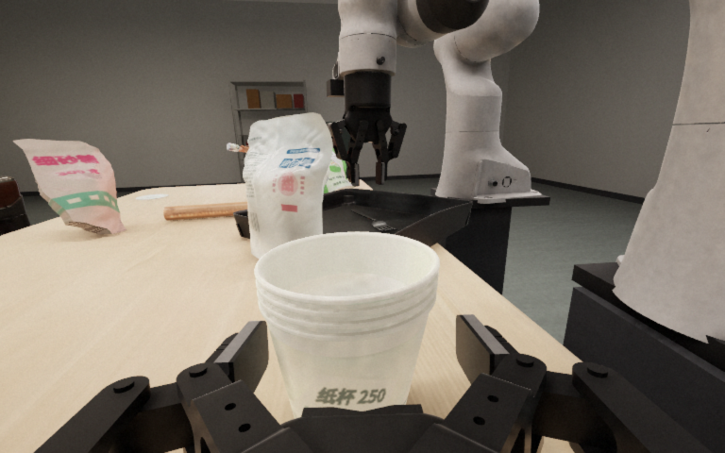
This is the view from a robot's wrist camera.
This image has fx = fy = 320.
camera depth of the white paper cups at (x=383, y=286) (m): 0.170
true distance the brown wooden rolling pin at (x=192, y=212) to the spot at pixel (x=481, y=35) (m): 0.619
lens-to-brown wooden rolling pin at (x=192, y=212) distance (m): 0.594
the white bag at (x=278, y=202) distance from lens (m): 0.328
